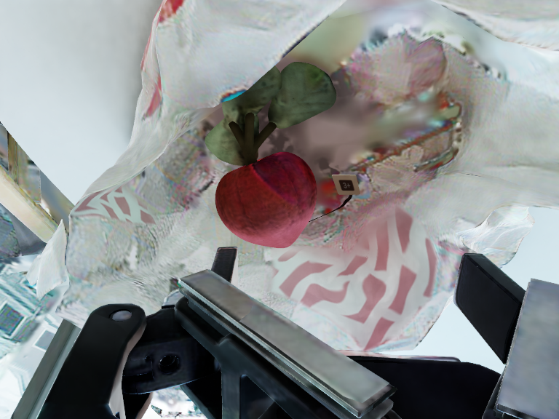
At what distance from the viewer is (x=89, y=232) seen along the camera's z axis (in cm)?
28.0

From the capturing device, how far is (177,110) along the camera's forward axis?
0.943ft

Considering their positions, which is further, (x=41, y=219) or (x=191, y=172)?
(x=41, y=219)

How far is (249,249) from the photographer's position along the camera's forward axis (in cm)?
40.5

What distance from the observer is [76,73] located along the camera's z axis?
1.068 ft

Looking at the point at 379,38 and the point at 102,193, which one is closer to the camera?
the point at 379,38

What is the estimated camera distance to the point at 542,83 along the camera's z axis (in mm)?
216

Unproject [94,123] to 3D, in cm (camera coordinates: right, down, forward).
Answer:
(-15.9, -7.4, 35.9)

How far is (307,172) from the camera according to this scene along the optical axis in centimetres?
30.3

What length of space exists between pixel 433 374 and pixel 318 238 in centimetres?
32.4

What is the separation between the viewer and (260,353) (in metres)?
0.09

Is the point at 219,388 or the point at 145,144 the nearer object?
the point at 219,388

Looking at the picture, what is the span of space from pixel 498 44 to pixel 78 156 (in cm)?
35.2

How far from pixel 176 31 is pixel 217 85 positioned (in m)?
0.04

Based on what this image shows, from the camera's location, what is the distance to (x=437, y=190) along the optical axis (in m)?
0.30

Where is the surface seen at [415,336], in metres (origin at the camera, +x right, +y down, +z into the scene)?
(0.092, 0.086, 0.282)

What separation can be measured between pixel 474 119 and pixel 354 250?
15.1 cm

